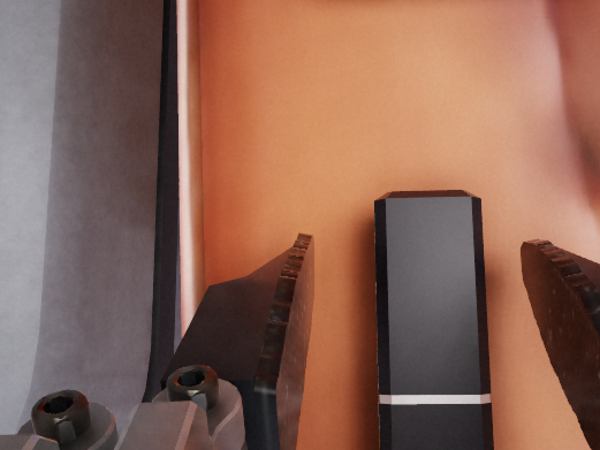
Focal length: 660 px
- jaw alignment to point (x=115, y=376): left: 6.6 inches, then down: 7.4 inches
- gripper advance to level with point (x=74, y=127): 9.8 inches
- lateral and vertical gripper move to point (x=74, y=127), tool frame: left: 7.1 inches, then down: 1.1 inches
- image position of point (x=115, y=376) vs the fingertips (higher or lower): lower
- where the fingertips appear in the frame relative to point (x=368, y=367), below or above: above
